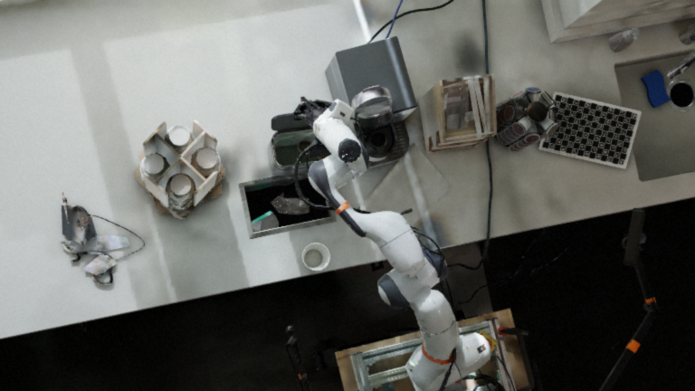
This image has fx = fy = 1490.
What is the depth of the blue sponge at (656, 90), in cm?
523.8
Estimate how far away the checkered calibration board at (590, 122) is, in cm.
494.2
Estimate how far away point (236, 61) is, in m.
4.826
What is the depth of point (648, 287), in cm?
451.4
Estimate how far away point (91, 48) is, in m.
4.778
